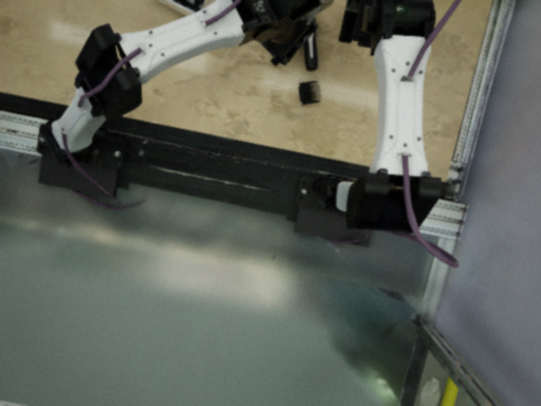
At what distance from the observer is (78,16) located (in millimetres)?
920

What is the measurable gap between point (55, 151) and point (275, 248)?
51.6 cm

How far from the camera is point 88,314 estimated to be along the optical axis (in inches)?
39.67

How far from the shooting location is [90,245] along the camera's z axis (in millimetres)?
985

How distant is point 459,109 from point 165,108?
26.72 inches

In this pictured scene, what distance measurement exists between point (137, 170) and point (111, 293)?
0.311 m

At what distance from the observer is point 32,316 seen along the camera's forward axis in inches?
39.80

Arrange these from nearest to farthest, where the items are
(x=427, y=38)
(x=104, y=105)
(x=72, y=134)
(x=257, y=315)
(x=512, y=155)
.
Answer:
(x=427, y=38), (x=104, y=105), (x=72, y=134), (x=512, y=155), (x=257, y=315)

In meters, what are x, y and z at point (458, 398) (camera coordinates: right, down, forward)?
(0.476, 0.495, 1.031)

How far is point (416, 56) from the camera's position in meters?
0.505

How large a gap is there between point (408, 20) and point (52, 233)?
897mm

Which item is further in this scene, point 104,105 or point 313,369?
point 313,369

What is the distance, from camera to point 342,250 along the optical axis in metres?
0.976

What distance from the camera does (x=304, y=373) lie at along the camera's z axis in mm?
1019

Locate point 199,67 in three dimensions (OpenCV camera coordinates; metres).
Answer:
(-0.164, -0.311, 0.931)

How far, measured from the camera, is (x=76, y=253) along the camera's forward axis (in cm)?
98.8

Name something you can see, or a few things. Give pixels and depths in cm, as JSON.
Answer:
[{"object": "black comb attachment", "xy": [304, 92], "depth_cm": 92.4}]

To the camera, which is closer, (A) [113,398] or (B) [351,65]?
(B) [351,65]
